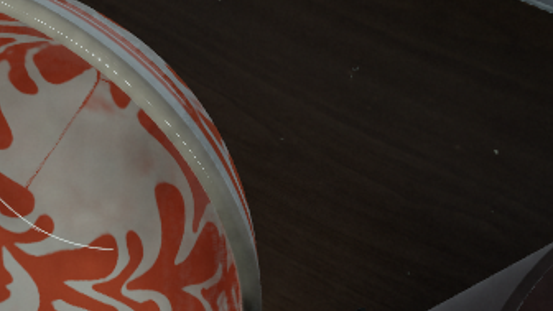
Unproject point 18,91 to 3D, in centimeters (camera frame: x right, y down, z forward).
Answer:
(-6.5, -1.6, 13.7)

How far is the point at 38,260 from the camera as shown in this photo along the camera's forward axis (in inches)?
6.03

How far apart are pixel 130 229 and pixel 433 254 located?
14.60 inches

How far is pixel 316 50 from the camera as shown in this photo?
1.778 feet

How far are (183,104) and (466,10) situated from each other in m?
0.544

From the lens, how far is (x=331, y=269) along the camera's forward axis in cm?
46.2

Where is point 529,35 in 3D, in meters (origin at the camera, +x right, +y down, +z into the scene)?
(0.227, -0.108, 0.580)

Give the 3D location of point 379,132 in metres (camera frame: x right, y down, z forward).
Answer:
(0.085, -0.018, 0.517)

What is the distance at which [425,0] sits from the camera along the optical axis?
1.905ft

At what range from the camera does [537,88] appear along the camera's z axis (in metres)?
0.557

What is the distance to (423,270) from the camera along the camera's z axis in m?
0.473

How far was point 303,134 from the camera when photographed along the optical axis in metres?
0.506

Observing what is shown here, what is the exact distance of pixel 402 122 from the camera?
1.719 feet

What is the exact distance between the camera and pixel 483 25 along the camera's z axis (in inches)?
22.74
